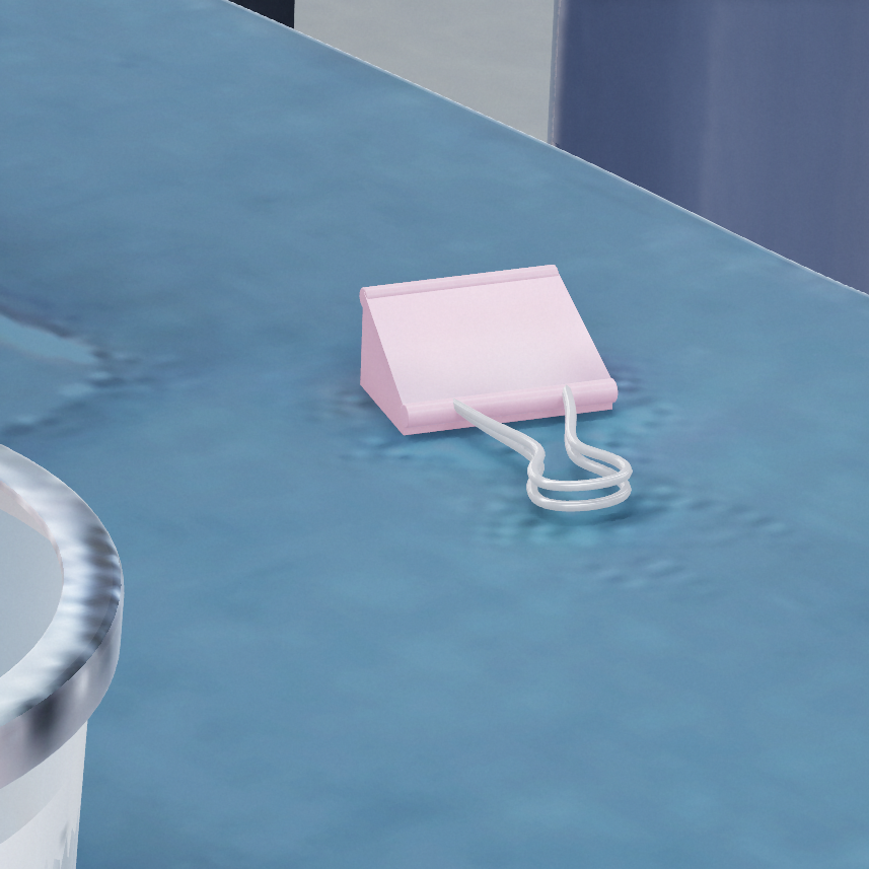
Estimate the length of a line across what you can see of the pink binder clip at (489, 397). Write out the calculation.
Real size ≈ 3.3 cm
Edge pixels: (382, 410), (615, 382)
Size in the image = sqrt((615 - 382)^2 + (410 - 382)^2) = 235 px
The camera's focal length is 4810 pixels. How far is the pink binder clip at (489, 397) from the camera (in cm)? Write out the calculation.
Depth = focal length * real size / size in the image = 4810 * 3.3 / 235 = 67.5 cm
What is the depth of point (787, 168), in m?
0.969
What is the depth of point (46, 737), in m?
0.467
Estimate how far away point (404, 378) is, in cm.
66.9
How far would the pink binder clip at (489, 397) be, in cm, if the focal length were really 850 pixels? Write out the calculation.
Depth = focal length * real size / size in the image = 850 * 3.3 / 235 = 11.9 cm
